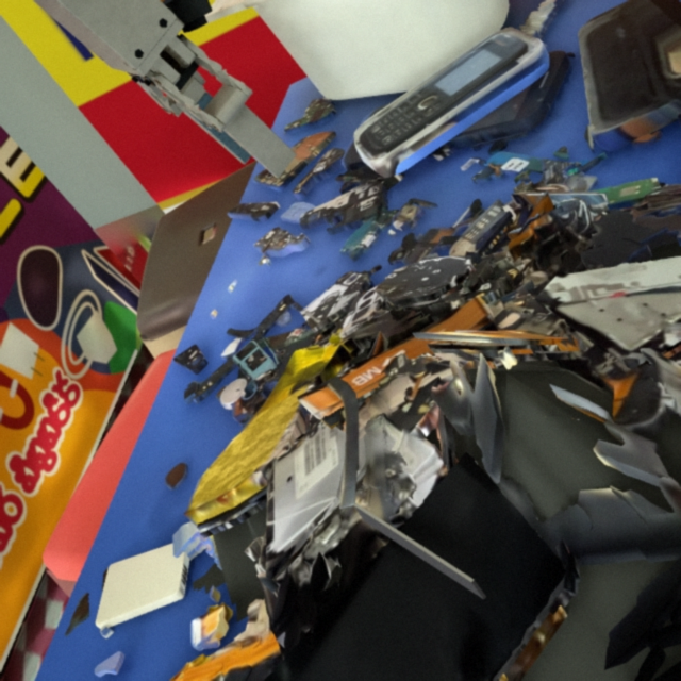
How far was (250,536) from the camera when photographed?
35.7 cm

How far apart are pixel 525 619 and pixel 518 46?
379 mm

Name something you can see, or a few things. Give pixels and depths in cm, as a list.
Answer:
- scrap (334, 527): 28.1 cm
- keypad phone (419, 123): 52.3 cm

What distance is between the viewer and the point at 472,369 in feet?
0.865

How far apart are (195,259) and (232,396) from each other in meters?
0.946

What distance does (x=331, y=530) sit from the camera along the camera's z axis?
281 mm

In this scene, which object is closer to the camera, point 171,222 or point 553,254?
point 553,254

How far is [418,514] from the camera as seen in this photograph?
10.34 inches

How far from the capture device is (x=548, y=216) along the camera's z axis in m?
0.381

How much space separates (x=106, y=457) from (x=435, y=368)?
2.962ft

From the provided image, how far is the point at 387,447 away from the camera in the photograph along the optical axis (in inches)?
11.35

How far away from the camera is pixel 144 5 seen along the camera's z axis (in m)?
0.519

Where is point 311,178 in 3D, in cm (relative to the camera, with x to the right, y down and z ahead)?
(-1.9, -10.7, 59.3)

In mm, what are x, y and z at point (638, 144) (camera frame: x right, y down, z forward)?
(142, -94, 428)

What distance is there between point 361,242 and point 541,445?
10.44 inches

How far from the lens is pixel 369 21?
0.576 metres

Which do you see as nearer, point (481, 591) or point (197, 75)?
point (481, 591)

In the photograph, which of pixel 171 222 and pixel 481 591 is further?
pixel 171 222
